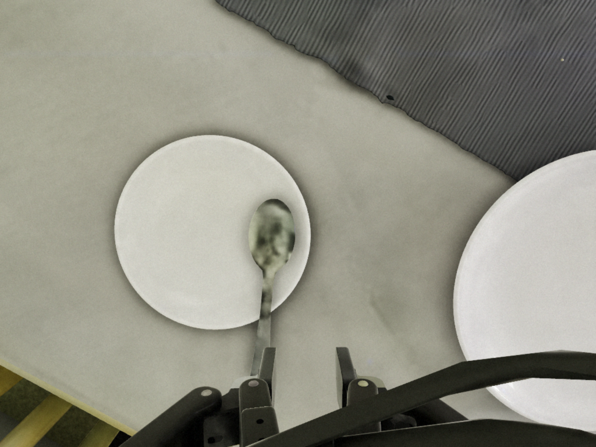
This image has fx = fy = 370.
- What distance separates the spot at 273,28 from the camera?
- about 25.2cm
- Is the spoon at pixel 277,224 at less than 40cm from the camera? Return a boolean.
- true
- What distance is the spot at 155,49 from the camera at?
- about 25.8cm
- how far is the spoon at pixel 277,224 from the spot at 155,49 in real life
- about 14.9cm
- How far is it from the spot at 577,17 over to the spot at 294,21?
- about 19.1cm
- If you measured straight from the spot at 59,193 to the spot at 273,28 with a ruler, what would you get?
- about 19.6cm
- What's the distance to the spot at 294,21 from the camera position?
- about 25.2cm
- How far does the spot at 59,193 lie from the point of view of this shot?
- about 27.1cm
